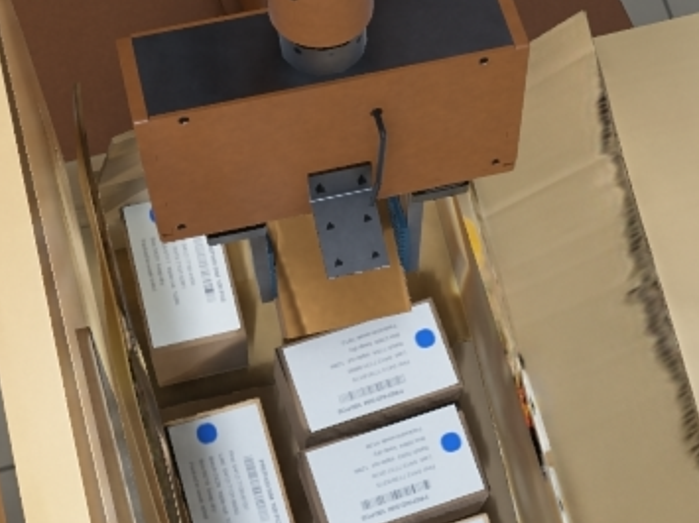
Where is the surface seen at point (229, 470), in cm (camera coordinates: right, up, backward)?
(-5.8, -10.1, -77.4)

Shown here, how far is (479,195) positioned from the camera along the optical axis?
78.7 cm

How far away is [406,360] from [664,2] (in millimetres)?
1176

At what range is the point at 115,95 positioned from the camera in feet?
4.980

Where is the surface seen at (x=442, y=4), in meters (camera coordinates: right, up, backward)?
(0.037, 0.102, -0.640)

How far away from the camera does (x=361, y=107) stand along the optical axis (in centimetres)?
63.7

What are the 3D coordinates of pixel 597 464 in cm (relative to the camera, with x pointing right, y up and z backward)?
(11.3, -9.3, -72.9)

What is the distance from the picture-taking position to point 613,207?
737 mm

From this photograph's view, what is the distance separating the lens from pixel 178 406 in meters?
0.846

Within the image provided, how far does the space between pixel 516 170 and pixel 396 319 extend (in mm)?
97

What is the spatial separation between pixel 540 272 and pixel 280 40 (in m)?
0.201

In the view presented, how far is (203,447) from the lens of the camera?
2.551 ft

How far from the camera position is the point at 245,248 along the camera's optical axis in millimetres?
884

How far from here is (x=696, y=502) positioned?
69.3 cm

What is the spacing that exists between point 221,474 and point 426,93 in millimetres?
235

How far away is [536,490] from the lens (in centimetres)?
78.1
